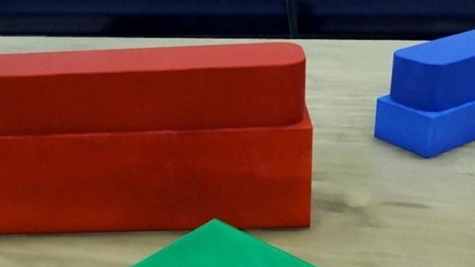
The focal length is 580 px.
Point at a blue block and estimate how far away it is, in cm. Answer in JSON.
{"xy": [429, 97], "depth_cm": 23.8}
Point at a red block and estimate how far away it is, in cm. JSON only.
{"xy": [209, 142], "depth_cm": 18.8}
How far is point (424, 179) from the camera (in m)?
0.229
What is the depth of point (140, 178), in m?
0.195
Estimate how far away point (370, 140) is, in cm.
26.5
